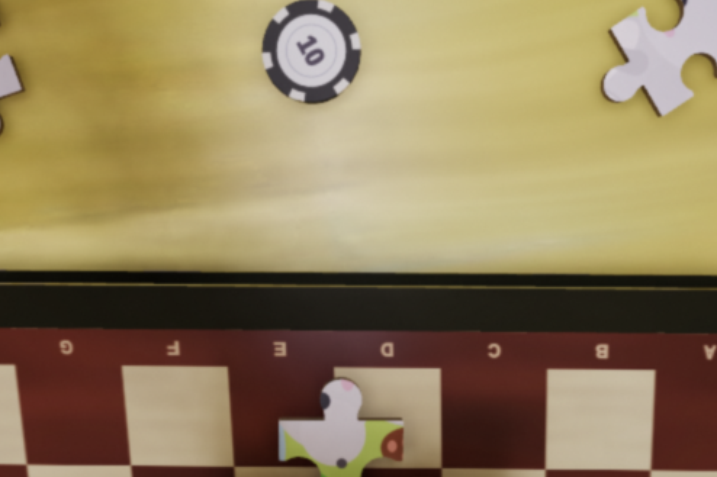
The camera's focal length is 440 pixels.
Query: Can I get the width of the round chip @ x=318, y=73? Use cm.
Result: about 4 centimetres
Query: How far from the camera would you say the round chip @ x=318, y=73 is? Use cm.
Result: about 18 centimetres
